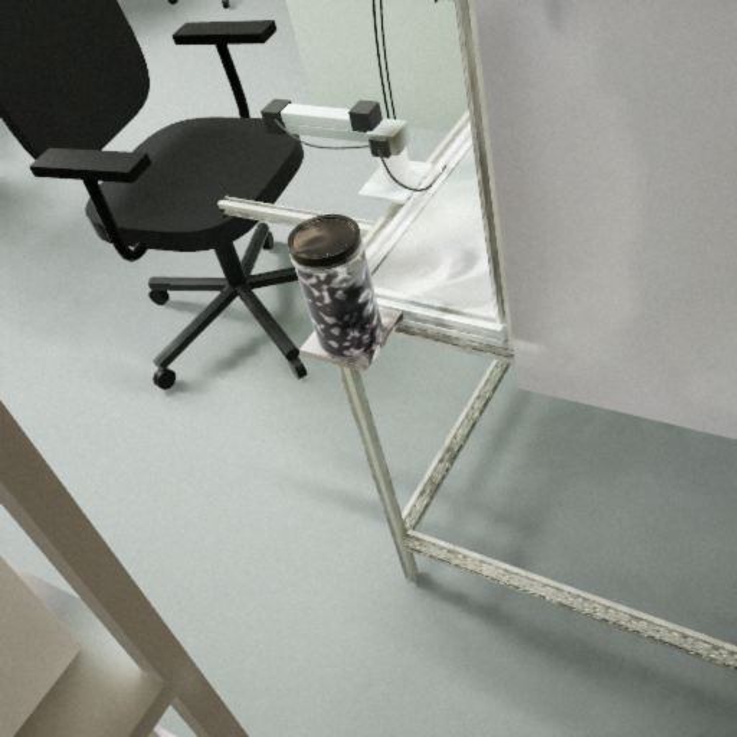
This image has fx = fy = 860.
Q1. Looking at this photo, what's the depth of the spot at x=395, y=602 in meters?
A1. Approximately 1.68 m

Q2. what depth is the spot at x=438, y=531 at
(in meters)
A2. Approximately 1.78 m

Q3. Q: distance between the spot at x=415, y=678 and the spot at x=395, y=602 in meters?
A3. Approximately 0.16 m

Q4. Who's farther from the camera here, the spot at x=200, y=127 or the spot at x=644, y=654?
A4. The spot at x=200, y=127

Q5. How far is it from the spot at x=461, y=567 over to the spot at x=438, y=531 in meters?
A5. Approximately 0.22 m

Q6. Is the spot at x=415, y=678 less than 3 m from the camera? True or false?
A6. True

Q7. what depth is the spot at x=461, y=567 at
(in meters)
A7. Approximately 1.56 m

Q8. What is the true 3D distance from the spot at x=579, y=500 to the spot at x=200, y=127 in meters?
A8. Approximately 1.33 m

